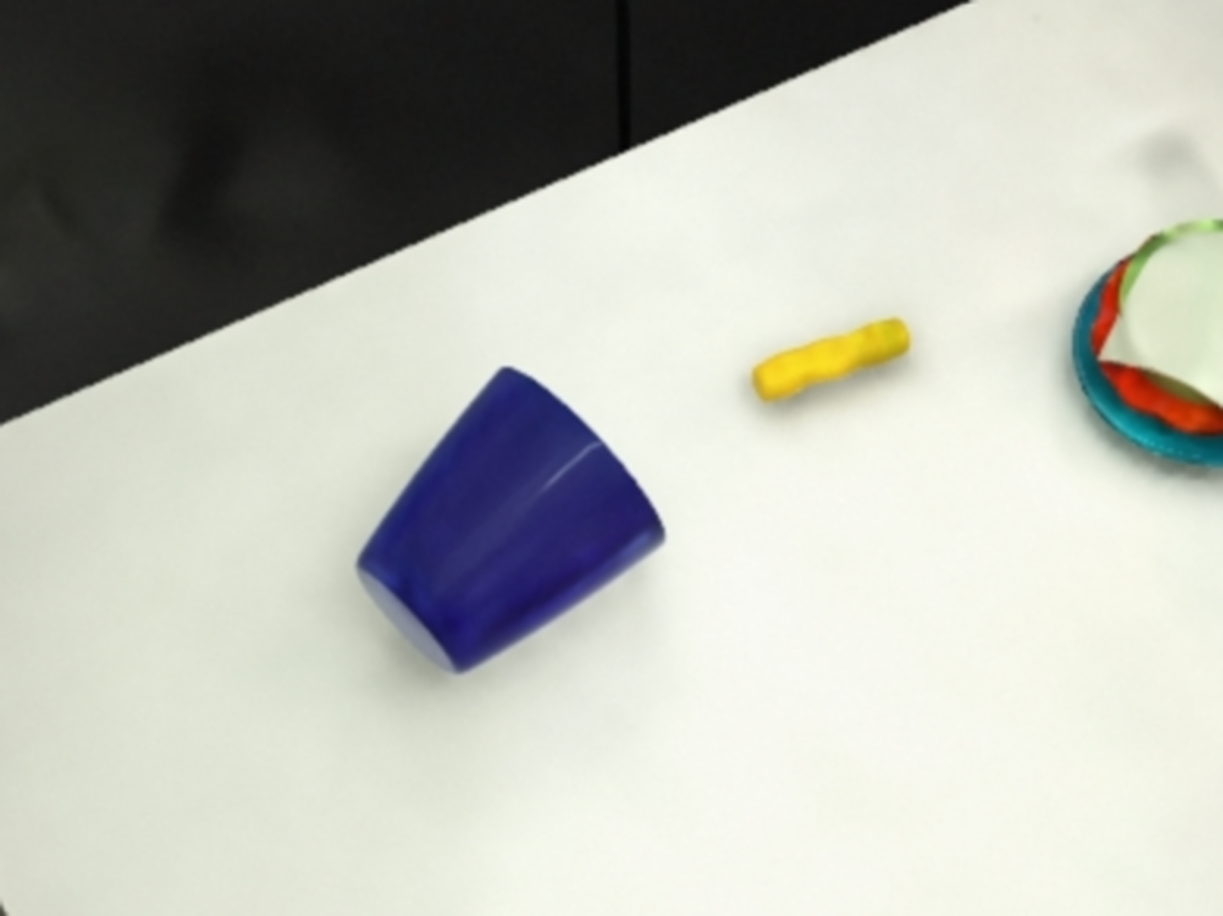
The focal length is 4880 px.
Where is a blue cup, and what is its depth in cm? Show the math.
Location: (468, 591)
Edges: (401, 636), (598, 439)
Span in the image = √((598 - 401)² + (636 - 439)²) = 279 px
Physical span ≈ 9.3 cm
Distance = focal length · physical span / span in the image = 4880 · 9.3 / 279 = 162.7 cm
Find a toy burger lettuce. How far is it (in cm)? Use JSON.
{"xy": [1139, 258], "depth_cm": 163.3}
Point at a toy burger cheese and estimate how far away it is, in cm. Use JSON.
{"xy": [1190, 296], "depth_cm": 162.3}
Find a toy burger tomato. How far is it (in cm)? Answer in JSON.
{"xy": [1127, 384], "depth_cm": 162.5}
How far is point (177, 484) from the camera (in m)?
1.637
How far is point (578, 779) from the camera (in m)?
1.566
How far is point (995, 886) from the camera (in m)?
1.538
